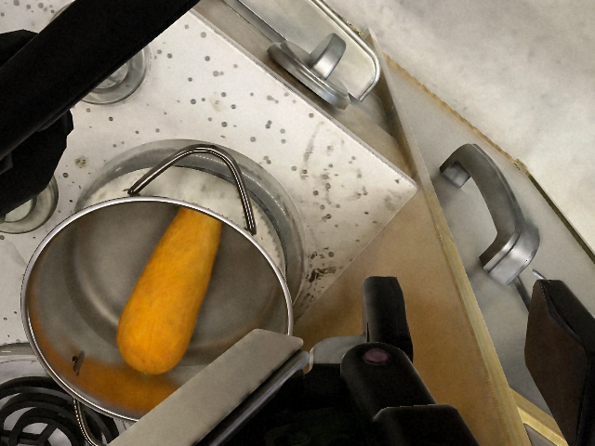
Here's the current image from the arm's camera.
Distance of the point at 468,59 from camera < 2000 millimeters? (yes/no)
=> yes
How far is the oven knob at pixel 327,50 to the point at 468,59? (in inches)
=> 22.6 inches
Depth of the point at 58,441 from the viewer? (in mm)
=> 475 millimeters
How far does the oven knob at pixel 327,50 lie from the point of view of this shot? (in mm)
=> 408 millimeters
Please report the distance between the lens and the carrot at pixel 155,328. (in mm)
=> 371 millimeters
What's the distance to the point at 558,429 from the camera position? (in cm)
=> 24.5 centimeters
